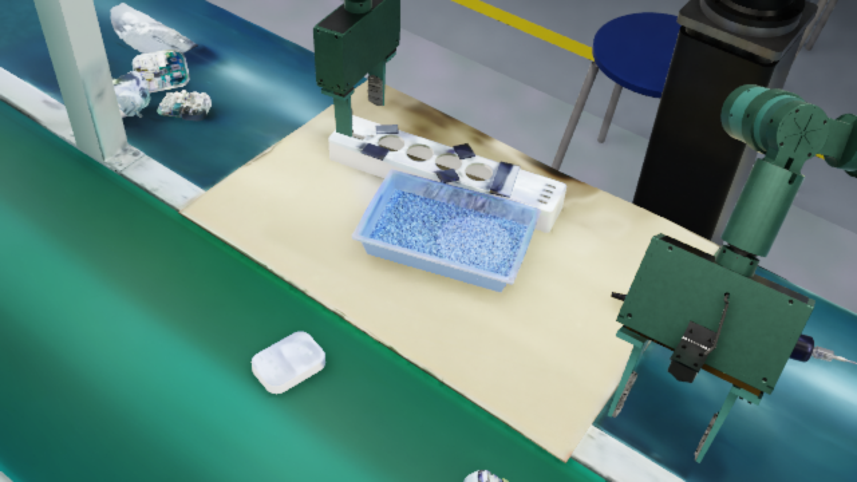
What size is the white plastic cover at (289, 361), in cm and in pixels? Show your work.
Actual size ≈ 8.5 cm
Edge pixels: (258, 380), (318, 344)
Size in the image = √((318 - 258)² + (380 - 344)²) = 70 px
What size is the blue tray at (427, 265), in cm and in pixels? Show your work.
Actual size ≈ 22.4 cm
Edge pixels: (368, 207), (526, 252)
Size in the image = √((526 - 368)² + (252 - 207)²) = 164 px
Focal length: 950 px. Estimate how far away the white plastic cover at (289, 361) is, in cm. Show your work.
Depth = focal length × actual size / size in the image = 950 × 8.5 / 70 = 115.4 cm
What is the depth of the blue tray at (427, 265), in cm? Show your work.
Depth = focal length × actual size / size in the image = 950 × 22.4 / 164 = 129.8 cm
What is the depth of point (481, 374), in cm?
116.0
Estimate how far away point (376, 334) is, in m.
1.197
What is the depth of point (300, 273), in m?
1.262
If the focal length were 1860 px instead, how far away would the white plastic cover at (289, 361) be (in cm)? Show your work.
Depth = focal length × actual size / size in the image = 1860 × 8.5 / 70 = 225.9 cm
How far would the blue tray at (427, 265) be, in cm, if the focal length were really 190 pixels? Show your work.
Depth = focal length × actual size / size in the image = 190 × 22.4 / 164 = 26.0 cm
